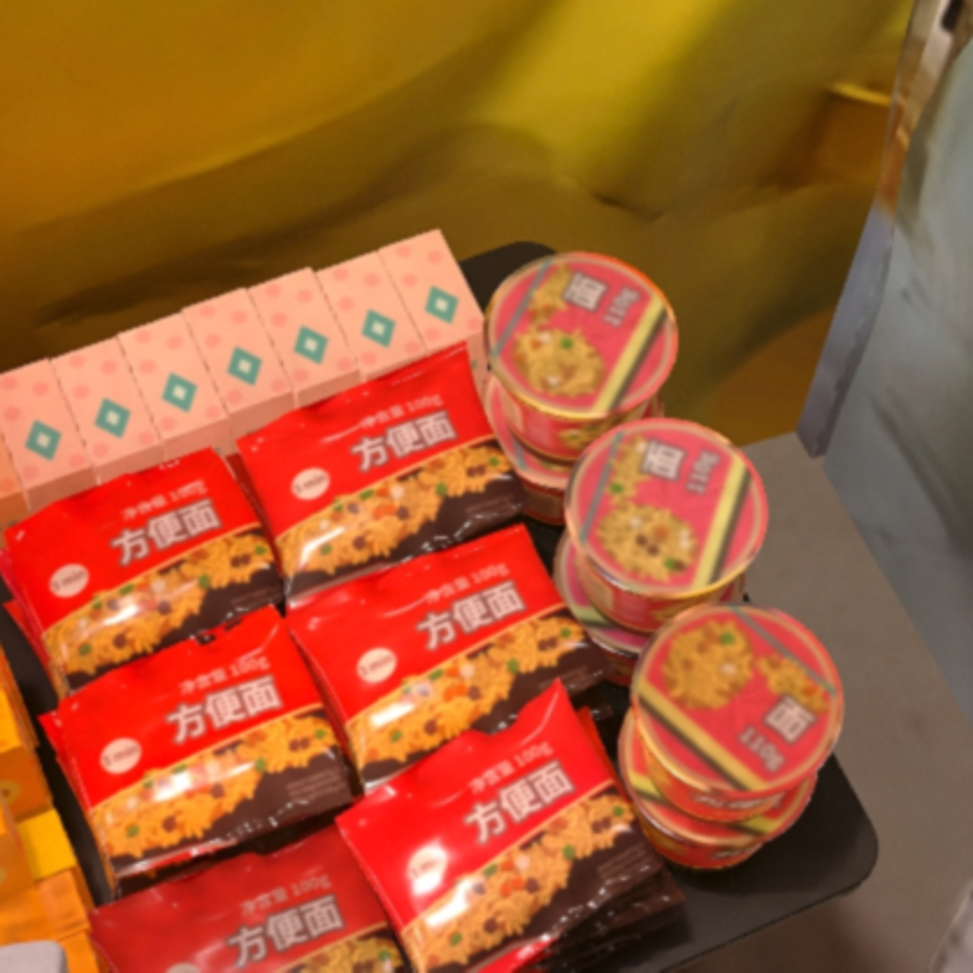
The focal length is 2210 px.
**Teleop here, how wide is the noodle tub at <704, 704> so I can set the jaws? Measure in m.**
0.14

